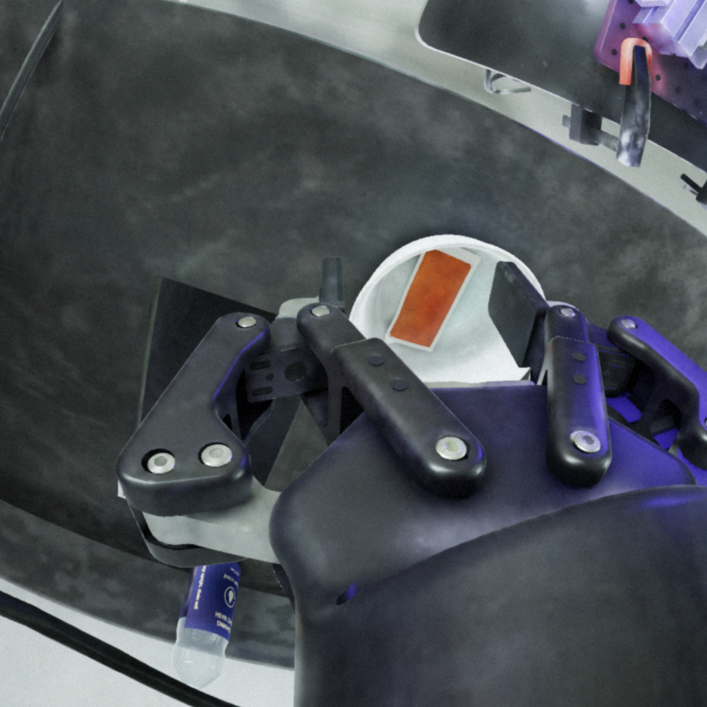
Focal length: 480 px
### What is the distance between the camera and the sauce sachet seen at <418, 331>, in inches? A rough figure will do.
12 in

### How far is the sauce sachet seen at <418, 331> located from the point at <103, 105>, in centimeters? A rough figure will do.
25 cm

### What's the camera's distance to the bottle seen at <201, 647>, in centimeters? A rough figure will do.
42 cm

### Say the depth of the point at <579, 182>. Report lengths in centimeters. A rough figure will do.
27 cm

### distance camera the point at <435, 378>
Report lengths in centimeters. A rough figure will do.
32 cm

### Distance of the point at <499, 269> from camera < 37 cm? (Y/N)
Y

